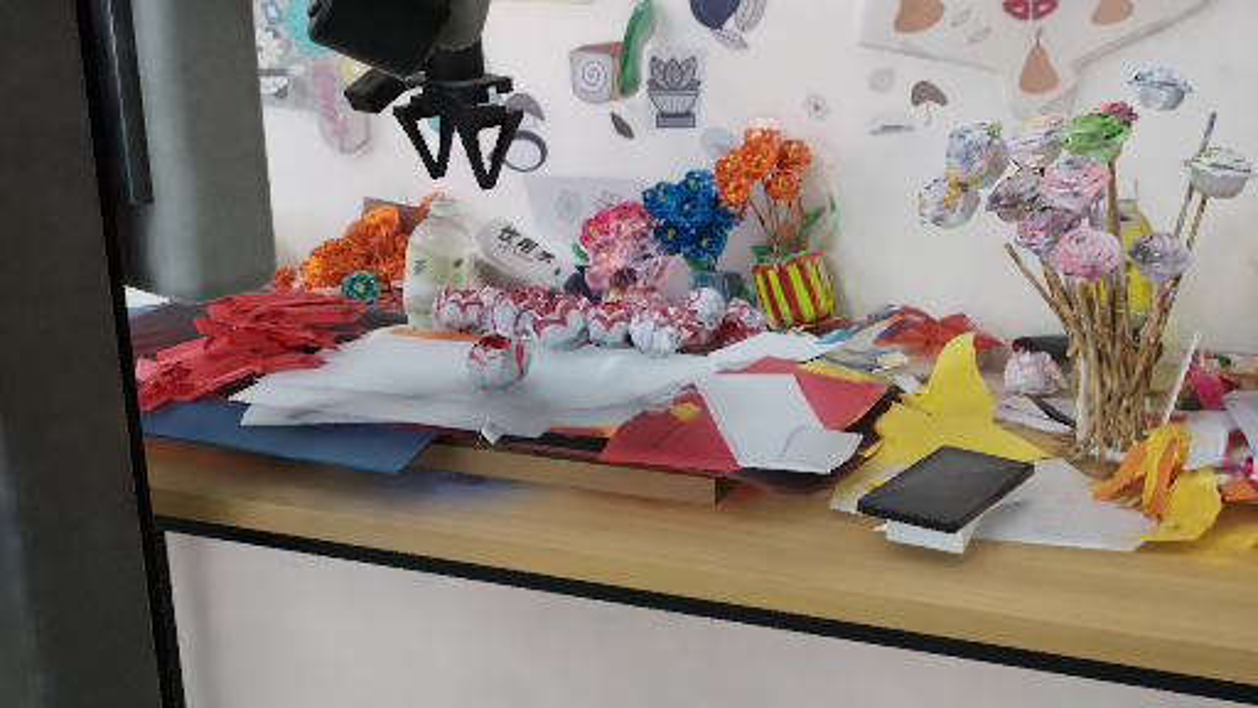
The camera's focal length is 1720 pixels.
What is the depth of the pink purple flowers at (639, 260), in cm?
176.0
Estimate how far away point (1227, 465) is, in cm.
131.8
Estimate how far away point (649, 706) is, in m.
2.03
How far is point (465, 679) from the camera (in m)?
2.13
